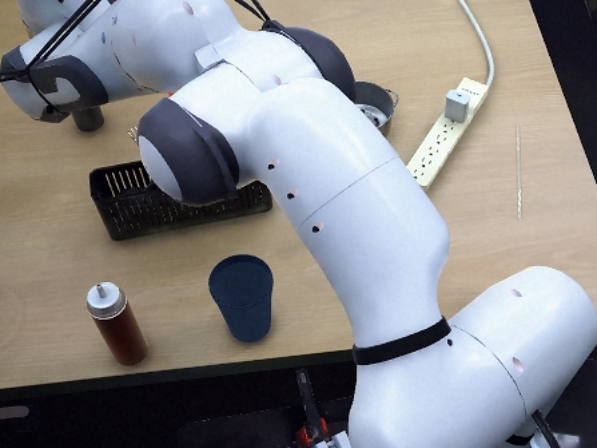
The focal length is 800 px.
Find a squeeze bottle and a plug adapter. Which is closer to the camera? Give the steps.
Squeeze bottle: at (120, 332), depth ≈ 105.0 cm
Plug adapter: at (460, 110), depth ≈ 135.4 cm
Comparison: 105.0 < 135.4
Closer to the camera: squeeze bottle
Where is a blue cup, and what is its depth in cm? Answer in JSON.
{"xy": [247, 286], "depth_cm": 115.0}
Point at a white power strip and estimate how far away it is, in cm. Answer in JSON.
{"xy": [436, 138], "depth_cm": 135.8}
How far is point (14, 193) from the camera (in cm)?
129.1
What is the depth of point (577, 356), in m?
0.686
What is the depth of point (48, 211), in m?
1.273
